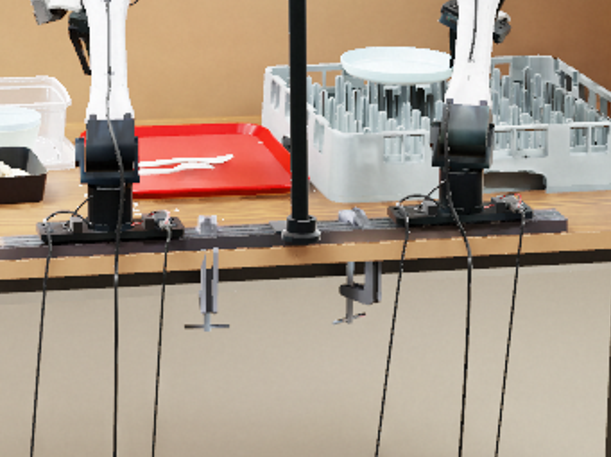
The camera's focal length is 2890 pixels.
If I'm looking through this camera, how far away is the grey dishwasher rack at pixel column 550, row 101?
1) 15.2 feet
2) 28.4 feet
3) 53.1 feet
1

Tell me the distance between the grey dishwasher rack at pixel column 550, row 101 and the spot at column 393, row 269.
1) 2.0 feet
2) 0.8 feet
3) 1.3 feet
1

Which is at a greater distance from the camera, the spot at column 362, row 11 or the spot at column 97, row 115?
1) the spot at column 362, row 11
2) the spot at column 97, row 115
1

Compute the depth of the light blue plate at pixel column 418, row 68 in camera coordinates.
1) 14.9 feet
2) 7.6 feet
1

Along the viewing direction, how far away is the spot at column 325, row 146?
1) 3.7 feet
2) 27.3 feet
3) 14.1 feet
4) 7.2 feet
3

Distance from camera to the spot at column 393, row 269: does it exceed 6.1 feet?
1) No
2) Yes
2

